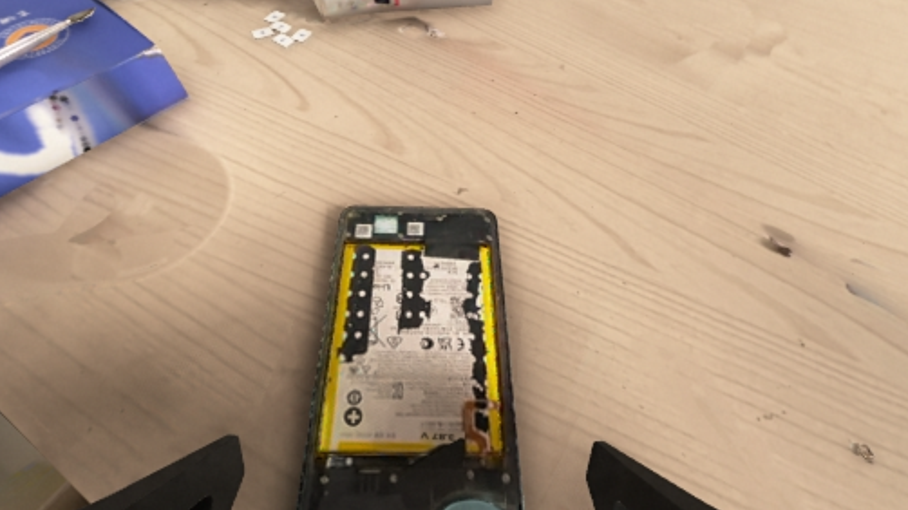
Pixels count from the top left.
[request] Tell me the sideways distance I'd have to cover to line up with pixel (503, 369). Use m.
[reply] Right: 0.032 m.
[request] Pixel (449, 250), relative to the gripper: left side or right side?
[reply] Right.
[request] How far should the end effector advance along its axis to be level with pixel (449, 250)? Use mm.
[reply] Roughly 77 mm.
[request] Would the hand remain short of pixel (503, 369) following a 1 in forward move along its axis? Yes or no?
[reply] Yes.
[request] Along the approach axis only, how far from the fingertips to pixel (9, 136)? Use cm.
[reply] Roughly 9.9 cm.
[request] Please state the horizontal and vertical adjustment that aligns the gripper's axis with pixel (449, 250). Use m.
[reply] Right: 0.012 m, up: 0.041 m.
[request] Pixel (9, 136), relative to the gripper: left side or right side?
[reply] Left.
